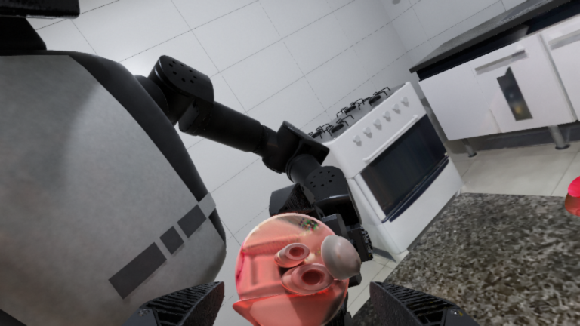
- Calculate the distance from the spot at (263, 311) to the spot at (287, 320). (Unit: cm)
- 1.6 cm
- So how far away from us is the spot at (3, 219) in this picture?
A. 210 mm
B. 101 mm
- A
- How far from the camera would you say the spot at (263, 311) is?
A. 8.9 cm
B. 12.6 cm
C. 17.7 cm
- C
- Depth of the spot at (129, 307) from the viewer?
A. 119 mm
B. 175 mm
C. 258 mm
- C
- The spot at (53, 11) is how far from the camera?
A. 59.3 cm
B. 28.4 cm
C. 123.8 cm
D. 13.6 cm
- B
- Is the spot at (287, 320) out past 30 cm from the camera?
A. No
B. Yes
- A
